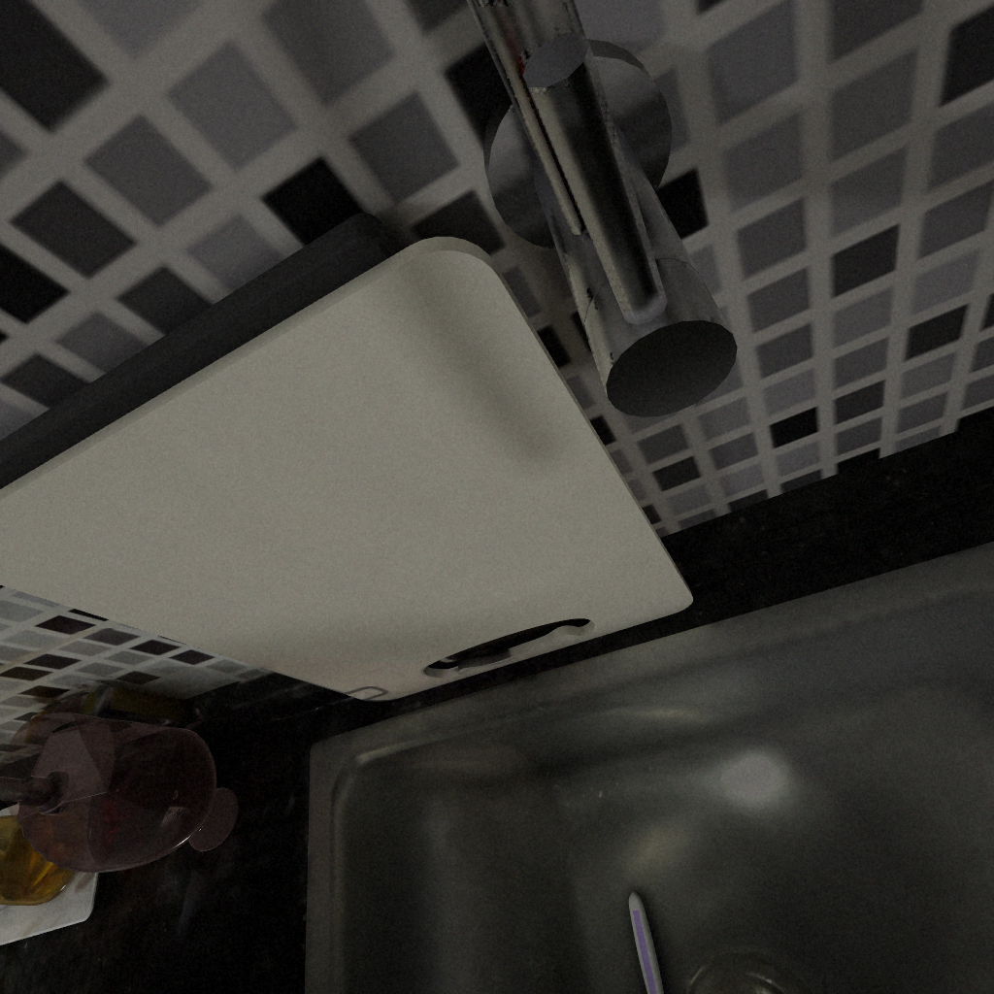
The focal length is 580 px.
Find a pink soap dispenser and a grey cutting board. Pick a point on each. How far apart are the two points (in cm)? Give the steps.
Pink soap dispenser: pixel (124, 802), depth ≈ 43.0 cm
Grey cutting board: pixel (300, 272), depth ≈ 17.6 cm
Offset in the image plane ≈ 36.5 cm
Depth offset = 43.0 - 17.6 = 25.4 cm
Straight-line distance = √(offset in the image plane² + depth offset²) = √(36.5² + 25.4²) = 44.5 cm
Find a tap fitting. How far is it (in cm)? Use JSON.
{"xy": [635, 329], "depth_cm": 11.5}
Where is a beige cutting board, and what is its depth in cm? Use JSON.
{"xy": [440, 535], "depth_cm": 29.3}
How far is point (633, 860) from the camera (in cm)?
48.4
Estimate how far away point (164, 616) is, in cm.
32.4
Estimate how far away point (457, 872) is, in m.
0.53
